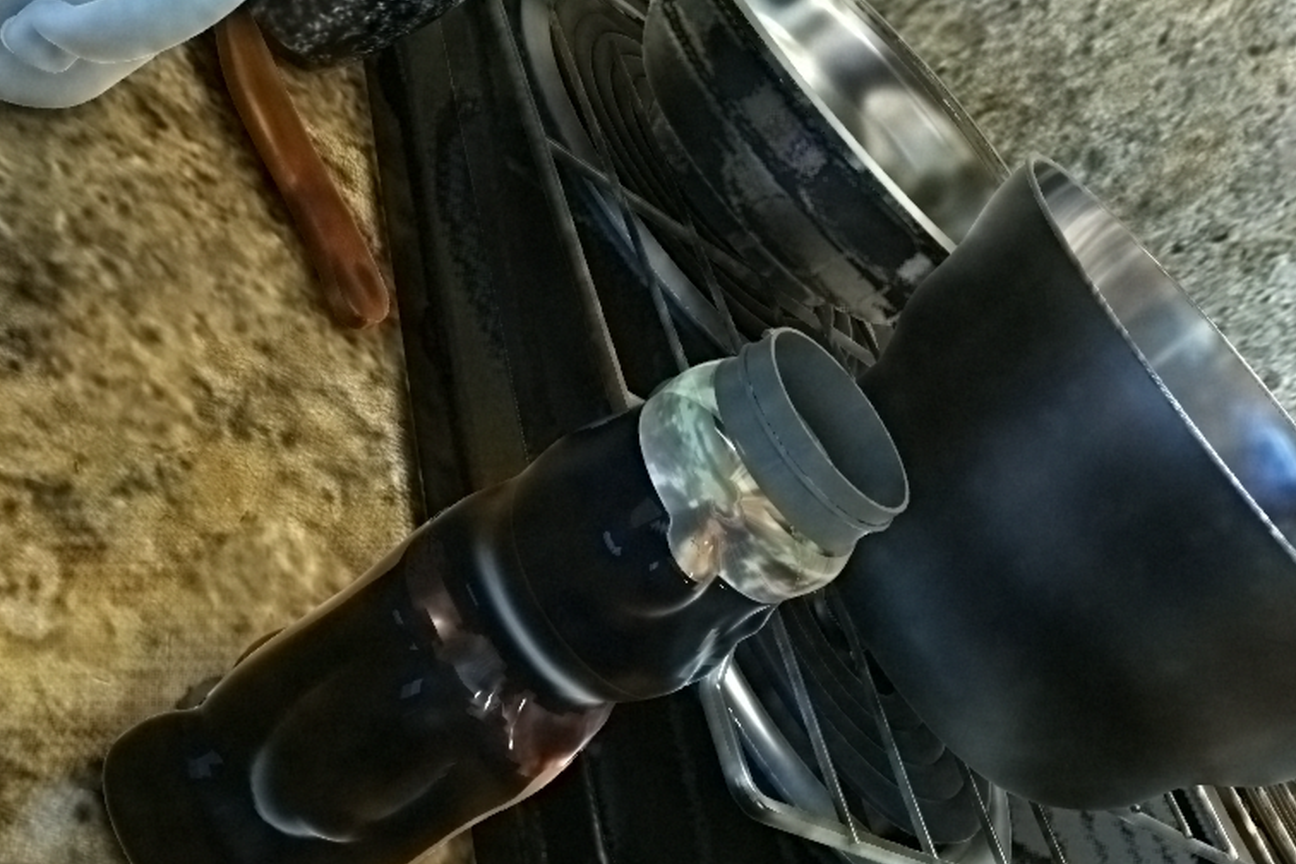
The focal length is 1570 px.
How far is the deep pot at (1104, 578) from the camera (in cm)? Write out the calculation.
Actual span ≈ 15.6 cm
Opposite edges: (901, 313), (1277, 783)
Span in pixels = √((1277 − 901)² + (783 − 313)²) = 602 px
Depth = focal length × actual span ÷ span in pixels = 1570 × 15.6 ÷ 602 = 40.7 cm
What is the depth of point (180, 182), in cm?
40.9
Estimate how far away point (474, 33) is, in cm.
58.9
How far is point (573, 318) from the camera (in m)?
0.508
